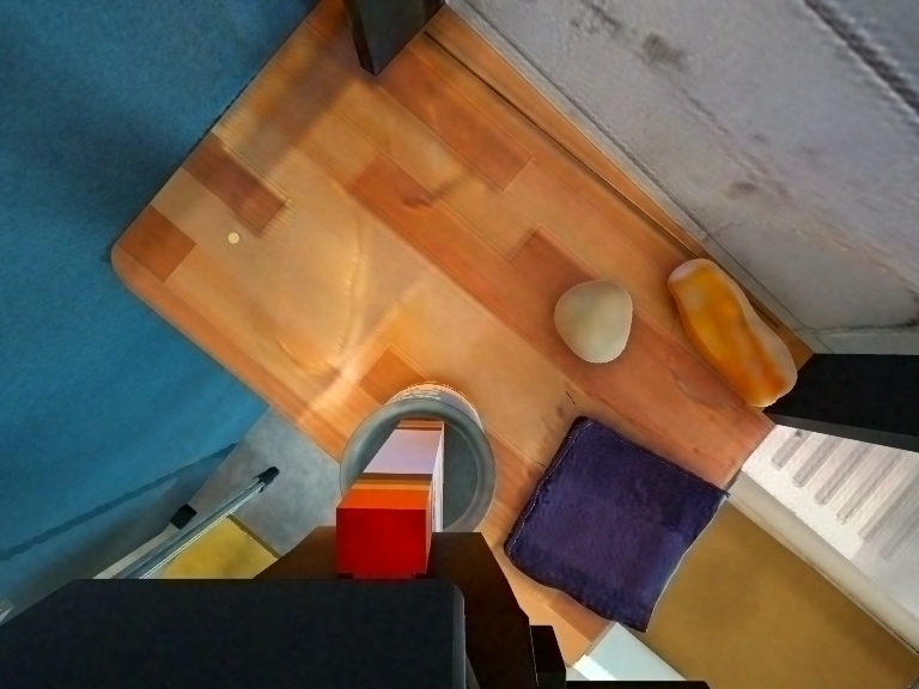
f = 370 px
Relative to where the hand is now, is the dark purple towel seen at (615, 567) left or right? right
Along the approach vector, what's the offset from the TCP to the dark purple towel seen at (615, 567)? about 13.3 centimetres
